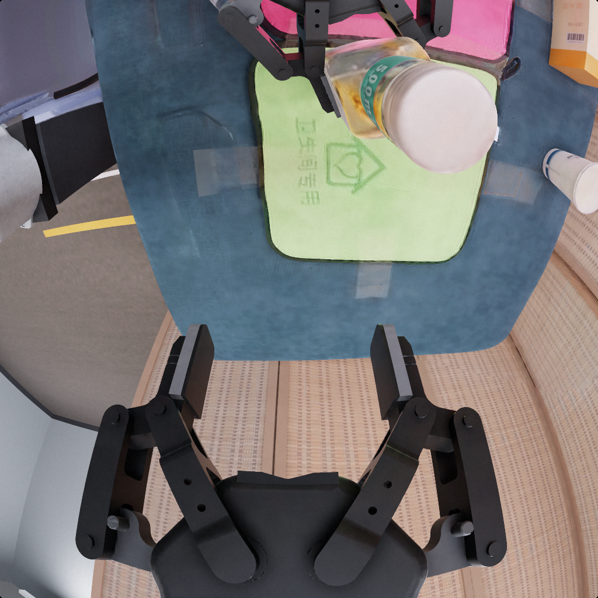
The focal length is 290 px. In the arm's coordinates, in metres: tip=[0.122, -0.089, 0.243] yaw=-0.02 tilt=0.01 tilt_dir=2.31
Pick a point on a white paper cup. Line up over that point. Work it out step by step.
White paper cup: pixel (555, 161)
Spot straight below the gripper: (298, 164)
Error right in the picture ≈ 0.355 m
Error up in the picture ≈ 0.065 m
Picture right, in the arm's axes = (cos(yaw), sin(yaw)) = (cos(-0.02), sin(-0.02)) = (1.000, -0.020)
Picture up, in the arm's axes = (-sin(yaw), cos(yaw)) = (0.020, 1.000)
Move = error right × picture right + error up × picture up = 0.355 × (1.000, -0.020) + 0.065 × (0.020, 1.000) = (0.356, 0.058) m
Target = tip + move = (0.122, -0.089) + (0.356, 0.058) = (0.478, -0.031) m
Length of the move = √(0.356² + 0.058²) = 0.361 m
Lined up before moving (within 0.02 m)? 0.361 ≥ 0.02, so no
